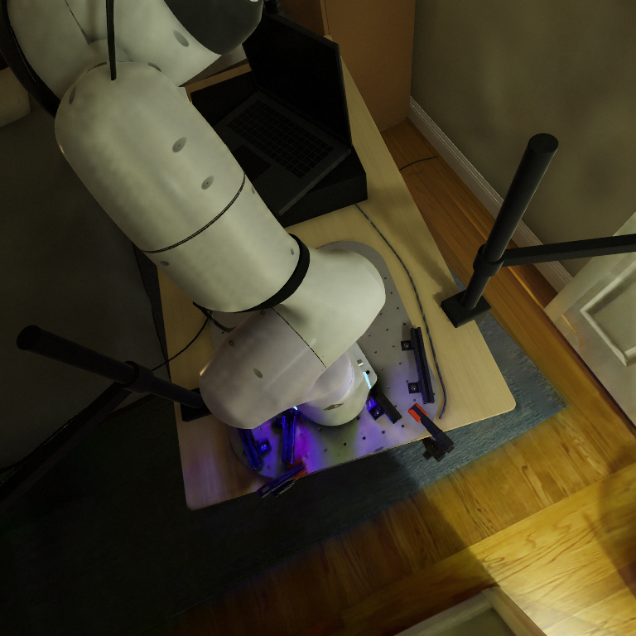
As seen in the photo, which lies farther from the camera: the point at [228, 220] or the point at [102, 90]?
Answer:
Looks like the point at [228, 220].
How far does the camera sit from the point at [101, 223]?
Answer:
Somewhere near 170 cm.
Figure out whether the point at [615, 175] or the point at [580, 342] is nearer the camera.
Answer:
Pretty sure it's the point at [615, 175].
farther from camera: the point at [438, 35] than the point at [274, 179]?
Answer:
yes
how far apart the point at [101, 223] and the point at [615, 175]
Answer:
About 199 cm.
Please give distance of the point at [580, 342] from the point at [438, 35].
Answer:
~149 cm
